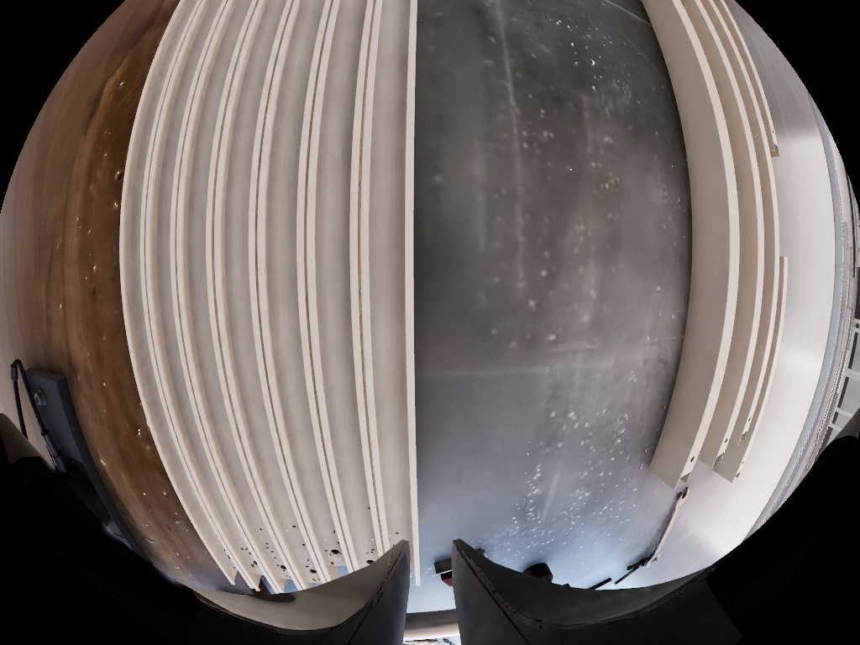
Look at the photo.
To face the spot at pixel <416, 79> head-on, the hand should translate 1cm to the left and 19cm up.
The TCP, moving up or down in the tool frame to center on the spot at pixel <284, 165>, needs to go 13cm up.
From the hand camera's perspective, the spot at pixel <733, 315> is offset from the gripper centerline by 7cm up.
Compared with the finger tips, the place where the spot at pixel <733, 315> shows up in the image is higher.
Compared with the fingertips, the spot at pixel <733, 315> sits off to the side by 22cm to the right.
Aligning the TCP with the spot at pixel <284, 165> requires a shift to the left.
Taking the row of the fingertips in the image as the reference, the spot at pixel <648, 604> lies below it.
